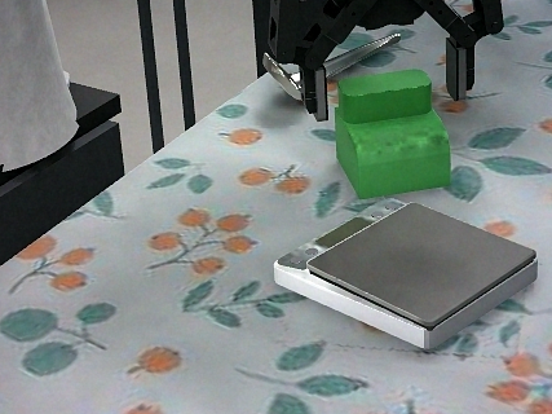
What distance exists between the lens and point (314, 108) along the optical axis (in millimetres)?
1044

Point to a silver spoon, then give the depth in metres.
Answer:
[335,66], 1.219 metres

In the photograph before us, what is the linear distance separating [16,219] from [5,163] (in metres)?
0.038

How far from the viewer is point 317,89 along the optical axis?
103.3 centimetres

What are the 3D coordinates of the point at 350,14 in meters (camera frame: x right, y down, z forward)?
(0.046, -0.118, 1.007)

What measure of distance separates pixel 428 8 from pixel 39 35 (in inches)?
10.56

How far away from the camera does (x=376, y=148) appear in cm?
104.1

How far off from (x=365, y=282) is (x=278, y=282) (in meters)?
0.062

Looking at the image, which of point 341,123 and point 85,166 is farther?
point 85,166

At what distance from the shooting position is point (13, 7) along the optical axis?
1.076 m

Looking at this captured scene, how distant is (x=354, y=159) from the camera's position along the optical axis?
1046 millimetres

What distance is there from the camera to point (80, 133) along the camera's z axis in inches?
45.59

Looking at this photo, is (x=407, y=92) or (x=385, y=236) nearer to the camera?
(x=385, y=236)

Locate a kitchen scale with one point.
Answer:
(350, 267)

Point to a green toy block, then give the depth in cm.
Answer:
(392, 130), 105.2 cm

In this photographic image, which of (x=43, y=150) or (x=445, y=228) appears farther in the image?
(x=43, y=150)

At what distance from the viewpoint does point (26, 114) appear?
1101 mm

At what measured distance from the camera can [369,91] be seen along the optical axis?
1.056 metres

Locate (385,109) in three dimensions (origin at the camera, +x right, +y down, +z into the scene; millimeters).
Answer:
(71, -63, 1060)

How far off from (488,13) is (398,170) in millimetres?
114
